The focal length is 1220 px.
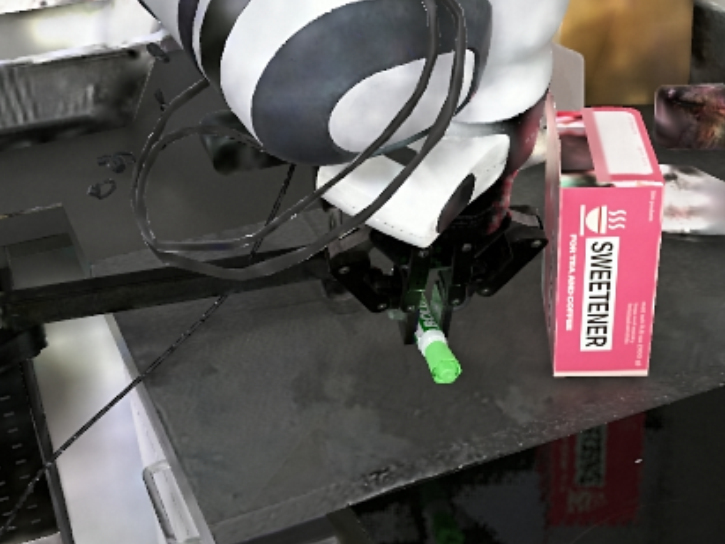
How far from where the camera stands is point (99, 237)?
106.9 cm

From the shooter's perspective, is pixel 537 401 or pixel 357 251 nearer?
pixel 357 251

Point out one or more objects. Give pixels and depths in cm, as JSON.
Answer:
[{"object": "shiny wrapper", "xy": [711, 218], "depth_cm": 100.8}, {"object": "pink sweetener box", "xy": [612, 318], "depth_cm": 82.4}]

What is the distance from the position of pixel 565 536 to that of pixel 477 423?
126 mm

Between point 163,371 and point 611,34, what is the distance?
60.3 centimetres

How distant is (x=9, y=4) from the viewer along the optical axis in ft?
4.467

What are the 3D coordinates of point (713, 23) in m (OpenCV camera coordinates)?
(0.346, -0.245, 1.193)

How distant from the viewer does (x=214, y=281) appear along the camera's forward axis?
866 millimetres

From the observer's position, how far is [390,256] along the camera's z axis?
0.702 m

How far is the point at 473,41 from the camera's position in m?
0.508

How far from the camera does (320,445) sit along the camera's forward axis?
0.802 m

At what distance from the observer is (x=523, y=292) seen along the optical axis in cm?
95.2

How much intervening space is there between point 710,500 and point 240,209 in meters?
0.530

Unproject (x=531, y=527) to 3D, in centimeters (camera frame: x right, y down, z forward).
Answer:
(10.0, 15.1, 71.4)

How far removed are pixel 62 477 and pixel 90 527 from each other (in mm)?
74

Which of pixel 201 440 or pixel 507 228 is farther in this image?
pixel 201 440

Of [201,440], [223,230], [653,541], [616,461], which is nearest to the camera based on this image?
[653,541]

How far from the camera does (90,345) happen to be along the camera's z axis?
1.174 metres
